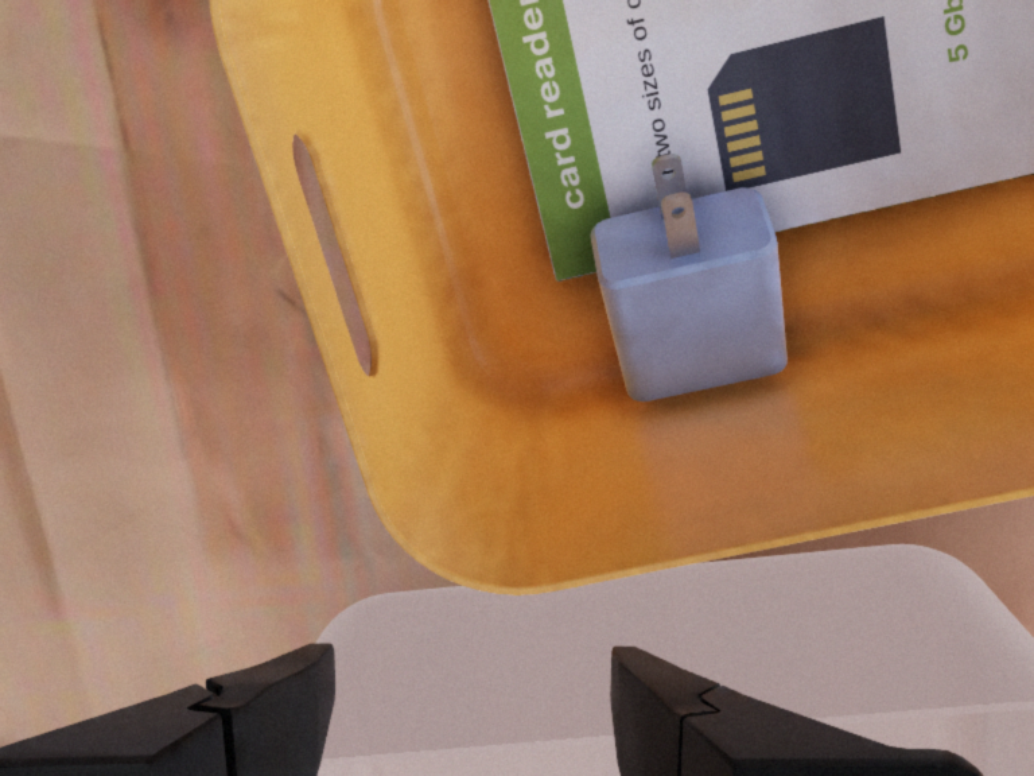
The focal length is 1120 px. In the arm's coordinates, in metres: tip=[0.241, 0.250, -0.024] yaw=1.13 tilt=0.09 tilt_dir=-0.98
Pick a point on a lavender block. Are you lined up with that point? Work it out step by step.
Lavender block: pixel (711, 284)
Where the gripper would land: (487, 579)
Offset right in the picture: about 0.045 m
Offset up in the picture: about 0.048 m
Picture right, in the arm's axes = (cos(yaw), sin(yaw)) = (cos(1.13), sin(1.13)) = (0.427, 0.904)
Picture up, in the arm's axes = (-sin(yaw), cos(yaw)) = (-0.904, 0.427)
Move = offset right * picture right + offset up * picture up = 0.045 * (0.427, 0.904) + 0.048 * (-0.904, 0.427) = (-0.024, 0.061) m
Target = tip + move = (0.241, 0.250) + (-0.024, 0.061) = (0.217, 0.311) m
Distance to move = sqrt((-0.024)^2 + 0.061^2) = 0.066 m
Lined up (within 0.02 m)? 0.066 >= 0.02, so no
